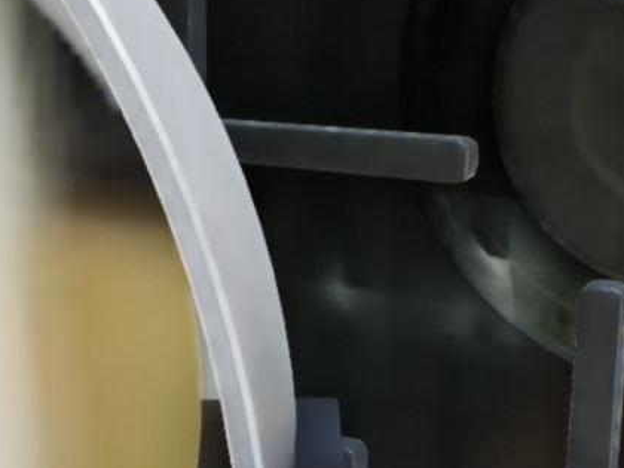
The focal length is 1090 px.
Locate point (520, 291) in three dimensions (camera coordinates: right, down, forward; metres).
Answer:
(0.052, 0.014, 0.276)

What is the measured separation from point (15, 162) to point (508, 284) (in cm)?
12.8

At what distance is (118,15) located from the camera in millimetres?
142

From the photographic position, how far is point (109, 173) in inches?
8.01

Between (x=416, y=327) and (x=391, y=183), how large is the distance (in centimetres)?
4.0

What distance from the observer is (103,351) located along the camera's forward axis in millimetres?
215

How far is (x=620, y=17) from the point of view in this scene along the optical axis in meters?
0.239

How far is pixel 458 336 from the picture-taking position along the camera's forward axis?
0.956ft

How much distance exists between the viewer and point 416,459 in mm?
305

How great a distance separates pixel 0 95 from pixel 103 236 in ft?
0.114

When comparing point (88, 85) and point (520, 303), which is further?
point (520, 303)

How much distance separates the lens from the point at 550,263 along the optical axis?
0.267 metres

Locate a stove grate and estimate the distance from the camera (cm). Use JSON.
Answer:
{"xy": [592, 410], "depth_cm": 23.1}

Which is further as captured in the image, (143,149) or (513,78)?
(513,78)

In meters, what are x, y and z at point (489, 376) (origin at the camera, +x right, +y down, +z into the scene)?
(0.046, 0.037, 0.290)

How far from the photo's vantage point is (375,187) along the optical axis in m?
0.293

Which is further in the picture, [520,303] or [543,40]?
[520,303]

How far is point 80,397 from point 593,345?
10.5cm
